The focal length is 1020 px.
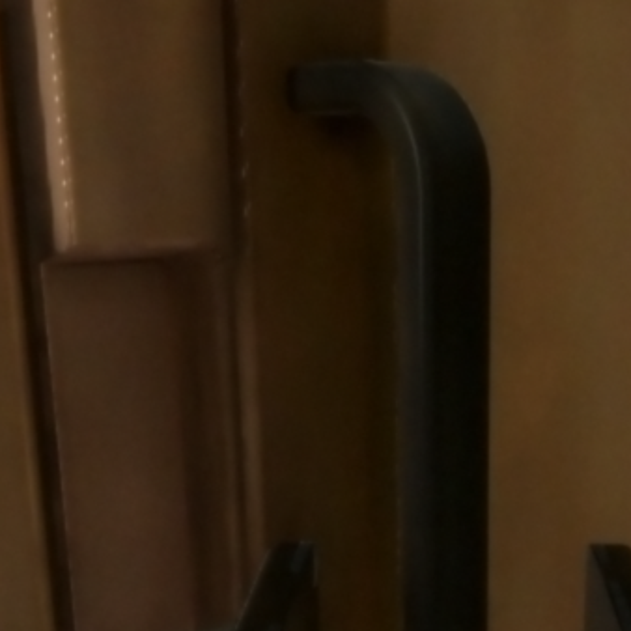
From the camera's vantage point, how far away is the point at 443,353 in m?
0.142

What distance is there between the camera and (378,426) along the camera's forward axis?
17.7 cm

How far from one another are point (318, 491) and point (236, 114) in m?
0.061

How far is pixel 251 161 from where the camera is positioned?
0.157m

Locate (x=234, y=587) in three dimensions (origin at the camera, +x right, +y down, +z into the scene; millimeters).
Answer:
(-13, 45, 167)

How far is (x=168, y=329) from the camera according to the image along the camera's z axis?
0.168 metres

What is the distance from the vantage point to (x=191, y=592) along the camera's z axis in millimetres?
174

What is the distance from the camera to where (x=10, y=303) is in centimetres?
15.0

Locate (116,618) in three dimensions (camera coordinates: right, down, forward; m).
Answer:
(-0.032, 0.049, 0.166)

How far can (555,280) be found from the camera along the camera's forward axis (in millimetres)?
209

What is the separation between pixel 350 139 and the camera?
0.167 meters

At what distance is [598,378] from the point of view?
22.2cm

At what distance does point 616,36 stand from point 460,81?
49mm

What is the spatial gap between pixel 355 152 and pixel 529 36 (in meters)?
0.053

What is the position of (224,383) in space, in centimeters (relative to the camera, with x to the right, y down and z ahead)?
(-1.4, 1.1, 16.3)

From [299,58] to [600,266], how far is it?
91 mm
